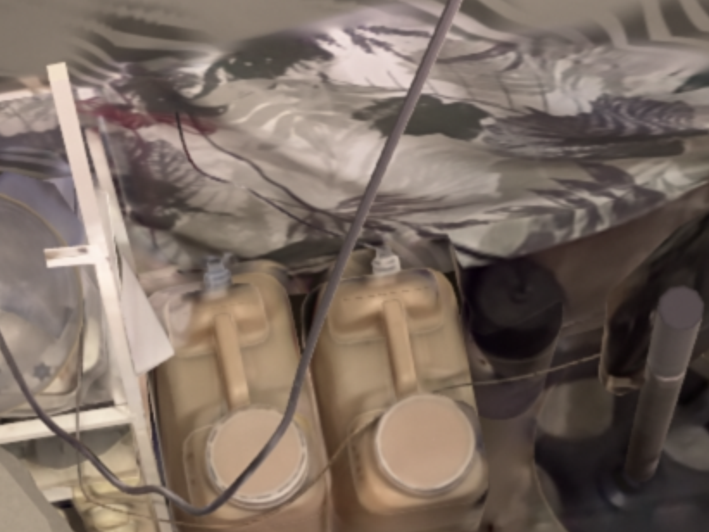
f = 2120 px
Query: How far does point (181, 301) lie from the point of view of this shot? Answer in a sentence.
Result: From the lens, point (181, 301) is about 258 centimetres away.
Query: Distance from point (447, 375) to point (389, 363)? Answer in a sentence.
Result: Point (447, 375) lies at a distance from point (389, 363) of about 7 centimetres.
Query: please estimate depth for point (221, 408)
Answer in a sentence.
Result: From the lens, point (221, 408) is about 260 centimetres away.
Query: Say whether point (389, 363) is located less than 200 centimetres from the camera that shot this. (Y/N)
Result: N.
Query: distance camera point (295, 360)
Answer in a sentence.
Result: The distance from the camera to point (295, 360) comes out to 263 centimetres.
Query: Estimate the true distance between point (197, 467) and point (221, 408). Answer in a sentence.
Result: From point (197, 467) to point (221, 408) it is 9 centimetres.
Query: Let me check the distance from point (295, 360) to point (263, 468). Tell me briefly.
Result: Straight-line distance, point (295, 360) to point (263, 468): 18 centimetres.
